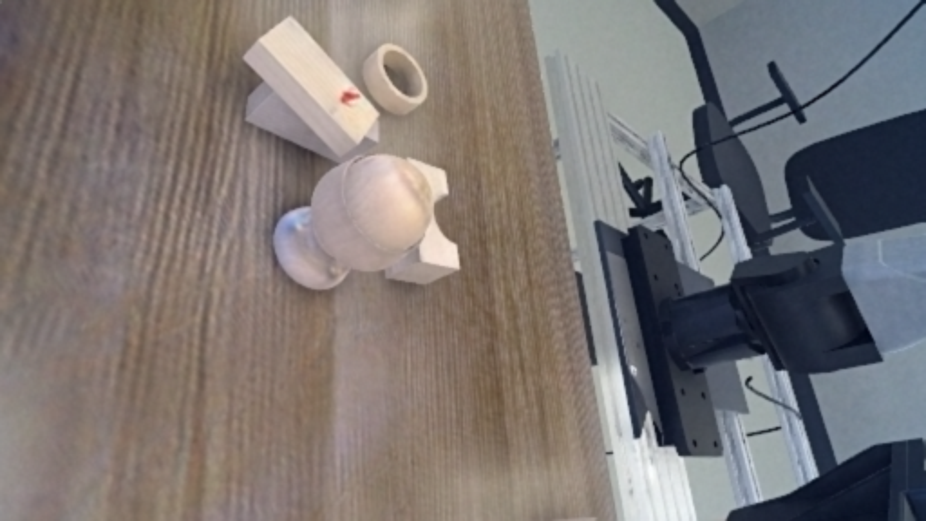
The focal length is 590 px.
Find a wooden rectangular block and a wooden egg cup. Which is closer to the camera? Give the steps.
Wooden rectangular block: pixel (344, 118), depth ≈ 27.4 cm
Wooden egg cup: pixel (339, 245), depth ≈ 24.4 cm
Comparison: 24.4 < 27.4
Answer: wooden egg cup
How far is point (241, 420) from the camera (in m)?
0.237
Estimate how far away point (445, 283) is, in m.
0.356
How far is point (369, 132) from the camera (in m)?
0.307
